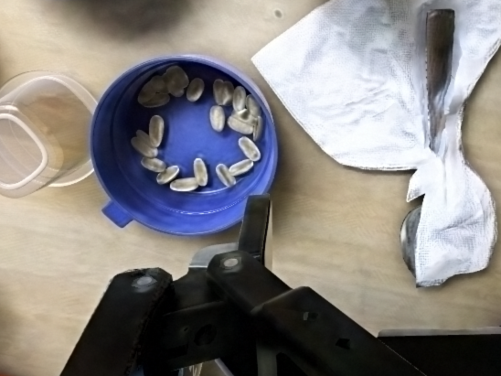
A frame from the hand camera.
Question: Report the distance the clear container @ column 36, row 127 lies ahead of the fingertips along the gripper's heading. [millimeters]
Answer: 104 mm

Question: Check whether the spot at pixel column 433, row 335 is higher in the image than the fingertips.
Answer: No

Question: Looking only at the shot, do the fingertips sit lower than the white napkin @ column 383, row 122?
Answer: Yes

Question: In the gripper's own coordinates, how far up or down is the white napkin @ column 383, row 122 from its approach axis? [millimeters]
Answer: Down: 15 mm

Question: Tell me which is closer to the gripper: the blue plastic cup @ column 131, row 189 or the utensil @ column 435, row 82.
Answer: The utensil

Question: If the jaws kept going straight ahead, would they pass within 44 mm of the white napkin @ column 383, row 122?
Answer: Yes

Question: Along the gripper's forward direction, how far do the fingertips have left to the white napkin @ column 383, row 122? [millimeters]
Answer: 162 mm

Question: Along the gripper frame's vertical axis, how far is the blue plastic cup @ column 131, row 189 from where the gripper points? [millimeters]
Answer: Down: 51 mm

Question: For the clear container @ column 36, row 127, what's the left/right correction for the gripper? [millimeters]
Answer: Left: 167 mm

